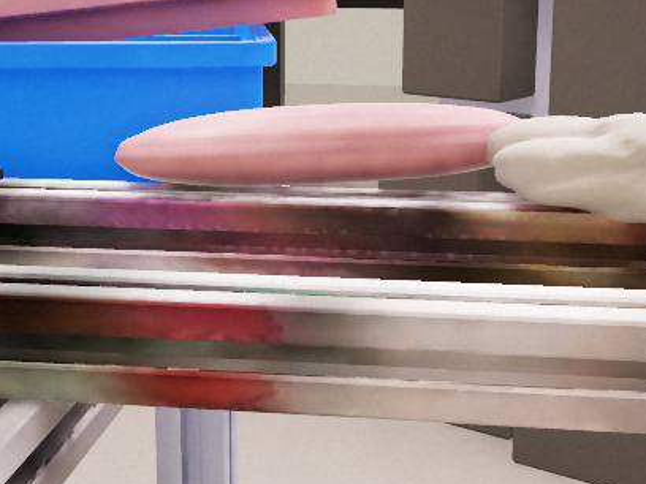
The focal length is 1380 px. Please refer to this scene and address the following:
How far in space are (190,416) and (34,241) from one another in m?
0.301

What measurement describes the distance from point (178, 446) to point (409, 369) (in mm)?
433

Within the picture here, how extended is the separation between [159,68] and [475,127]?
4.80 inches

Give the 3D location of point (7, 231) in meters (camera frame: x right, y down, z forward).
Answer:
(-0.115, -0.004, 0.497)

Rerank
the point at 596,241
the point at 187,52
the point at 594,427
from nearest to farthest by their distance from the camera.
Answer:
1. the point at 594,427
2. the point at 596,241
3. the point at 187,52

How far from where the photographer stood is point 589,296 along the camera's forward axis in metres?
0.359

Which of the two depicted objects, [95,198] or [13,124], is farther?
[13,124]

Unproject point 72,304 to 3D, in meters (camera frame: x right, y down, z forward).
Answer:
(-0.065, 0.016, 0.357)

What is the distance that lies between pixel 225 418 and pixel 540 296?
42.9cm

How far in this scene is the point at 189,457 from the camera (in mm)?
784

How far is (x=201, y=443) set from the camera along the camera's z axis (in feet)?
2.518

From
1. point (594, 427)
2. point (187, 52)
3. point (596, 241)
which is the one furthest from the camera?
point (187, 52)

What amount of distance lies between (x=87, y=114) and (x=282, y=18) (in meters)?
0.086

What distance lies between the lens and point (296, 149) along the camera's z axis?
1.547 feet

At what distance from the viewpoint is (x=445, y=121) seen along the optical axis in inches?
18.84

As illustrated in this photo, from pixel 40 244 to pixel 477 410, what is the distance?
0.206 meters

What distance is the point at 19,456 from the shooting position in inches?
13.69

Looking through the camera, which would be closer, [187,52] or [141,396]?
[141,396]

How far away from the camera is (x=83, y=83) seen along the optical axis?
1.683 feet

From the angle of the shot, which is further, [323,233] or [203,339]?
[323,233]

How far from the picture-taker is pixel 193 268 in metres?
0.481

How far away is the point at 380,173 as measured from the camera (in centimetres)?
48.1

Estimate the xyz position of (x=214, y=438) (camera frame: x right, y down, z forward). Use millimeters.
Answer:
(-60, 110, 766)
